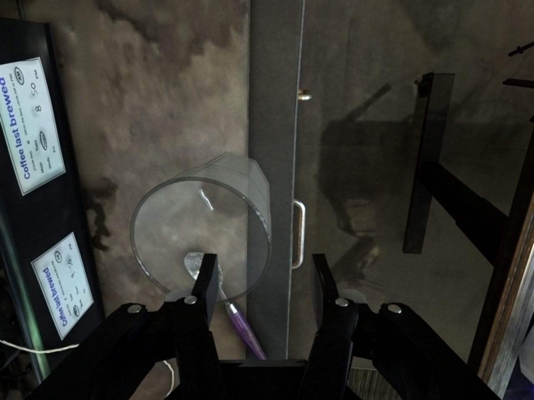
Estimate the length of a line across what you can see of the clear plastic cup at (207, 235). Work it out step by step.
True span ≈ 9.7 cm
Opposite edges: (140, 267), (269, 208)
Span in the image = √((269 − 140)² + (267 − 208)²) = 142 px
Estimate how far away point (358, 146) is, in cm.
116.5
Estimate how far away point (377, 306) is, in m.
1.387
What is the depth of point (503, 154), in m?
1.128
